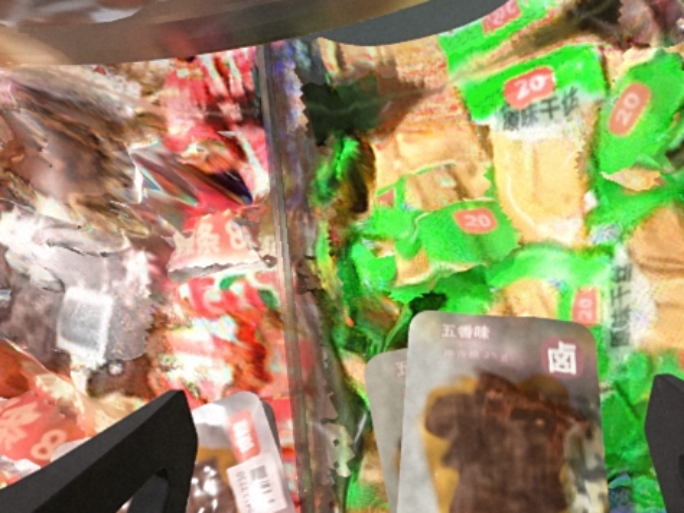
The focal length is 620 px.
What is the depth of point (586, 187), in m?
0.286
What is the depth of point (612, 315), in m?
0.286
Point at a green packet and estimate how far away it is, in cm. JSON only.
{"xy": [488, 239], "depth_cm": 29.4}
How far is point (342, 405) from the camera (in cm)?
30.2
